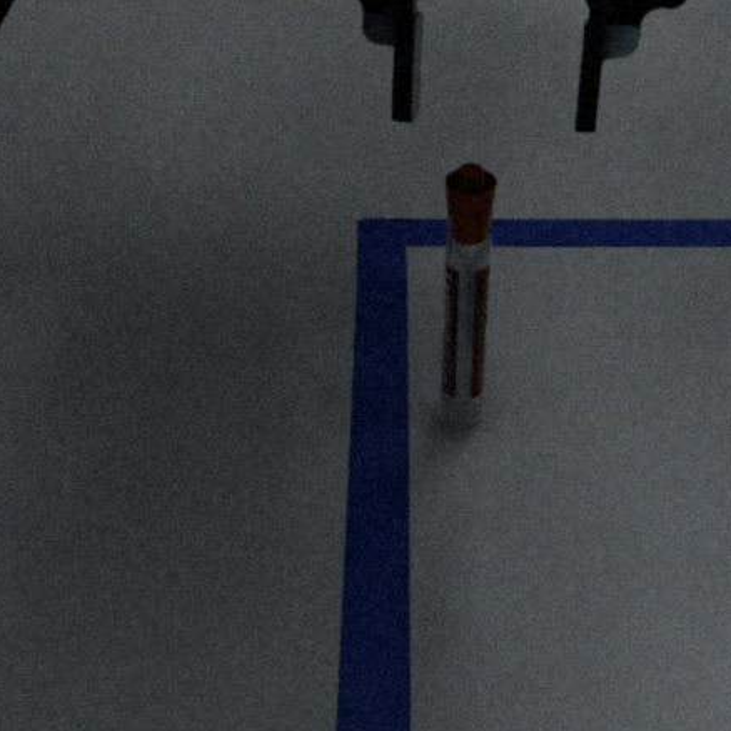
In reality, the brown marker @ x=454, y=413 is 17mm wide.
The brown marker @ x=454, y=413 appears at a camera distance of 500mm.
